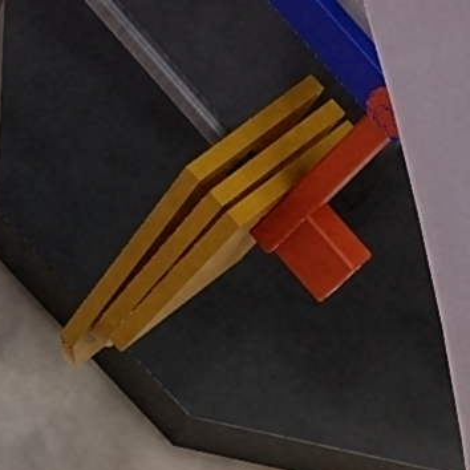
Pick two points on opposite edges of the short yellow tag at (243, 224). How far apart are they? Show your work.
Real span ≈ 6.6 cm
Opposite edges: (119, 349), (348, 120)
Span in the image = √((348 - 119)² + (349 - 120)²) = 324 px
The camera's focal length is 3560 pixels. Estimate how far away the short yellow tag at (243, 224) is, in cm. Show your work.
Distance from the camera = focal length × real span / span in the image = 3560 × 6.6 / 324 = 72.5 cm
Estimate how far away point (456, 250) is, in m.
0.236
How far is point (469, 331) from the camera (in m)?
0.235
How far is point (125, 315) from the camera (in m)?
0.724
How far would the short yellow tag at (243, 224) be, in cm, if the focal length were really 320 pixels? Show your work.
Distance from the camera = focal length × real span / span in the image = 320 × 6.6 / 324 = 6.5 cm
